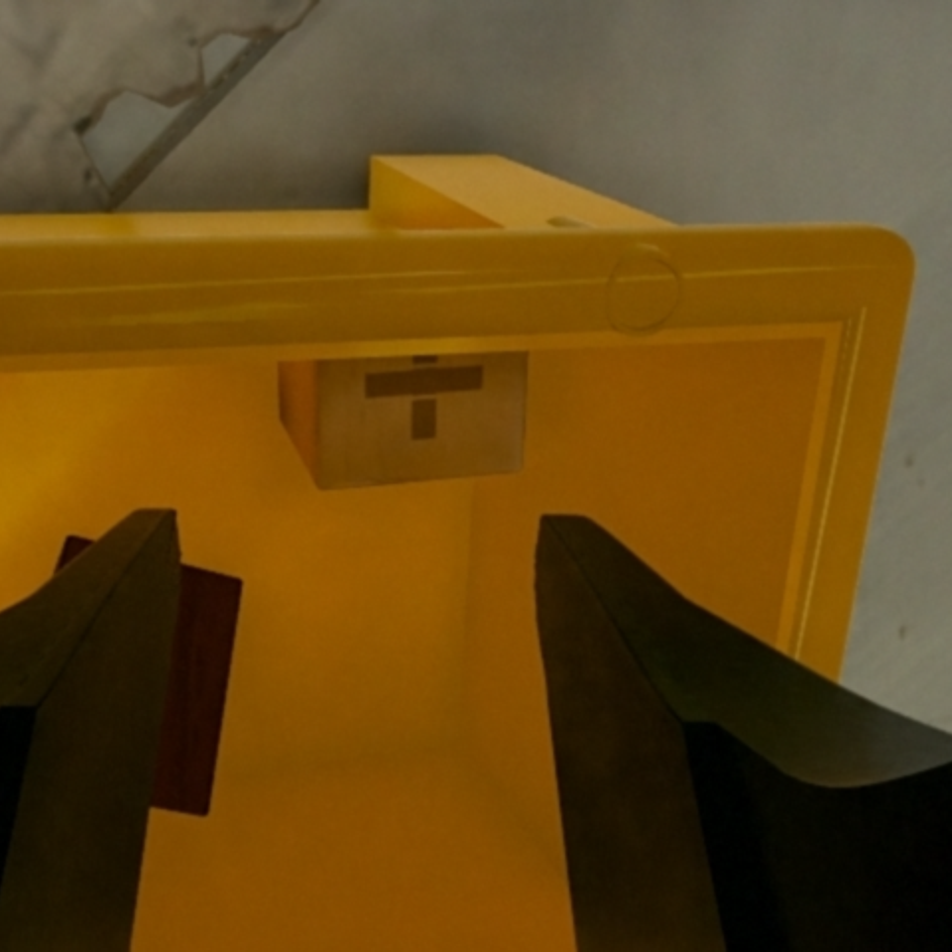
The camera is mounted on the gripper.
The surface at <235, 10> sits on which side of the fingers, left or right?
Left.
The surface at <133, 155> sits on which side of the fingers, left or right?
Left.
How much more forward travel do the fingers need to be level with the surface at <407, 56>? Round it. Say it as you would aloud.
Eight centimetres.
What's the distance to the surface at <133, 155> from the camera position? Round it. Say it as you would aloud.
Eighteen centimetres.
tcp to the surface at <235, 10> along the approach axis, how far
Round it. Say it as you would aloud.
Eight centimetres.
